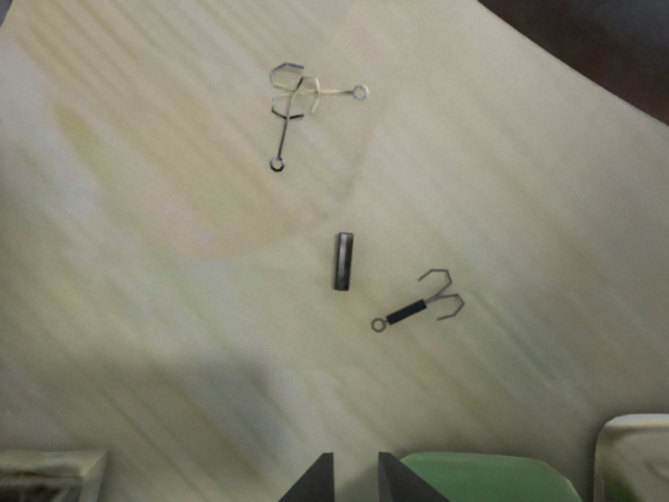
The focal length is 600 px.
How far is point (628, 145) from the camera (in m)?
0.173
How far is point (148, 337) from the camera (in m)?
0.180
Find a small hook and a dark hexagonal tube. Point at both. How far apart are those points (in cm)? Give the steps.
Small hook: pixel (393, 317), depth ≈ 17.5 cm
Dark hexagonal tube: pixel (346, 247), depth ≈ 17.1 cm
Offset across the image ≈ 2.5 cm
Depth offset = 17.5 - 17.1 = 0.4 cm
Distance = sqrt(offset across the image^2 + depth offset^2) = sqrt(2.5^2 + 0.4^2) = 2.5 cm
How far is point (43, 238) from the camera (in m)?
0.178
